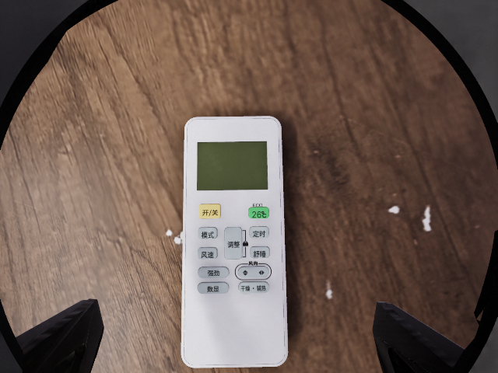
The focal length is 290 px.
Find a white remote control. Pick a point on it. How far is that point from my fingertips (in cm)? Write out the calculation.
Where the fingertips would meet: pixel (237, 319), depth ≈ 10.3 cm
White remote control: pixel (247, 229), depth ≈ 15.4 cm
Forward = object depth − fingertip depth = 15.4 − 10.3 = 5.1 cm
Right of the fingertips ≈ 0.3 cm
Down from the fingertips ≈ -2.4 cm
Distance = √(forward² + right² + down²) = √(5.1² + 0.3² + (-2.4)²) = 5.6 cm
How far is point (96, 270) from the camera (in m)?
0.17
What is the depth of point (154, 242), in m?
0.17
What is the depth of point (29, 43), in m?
0.01
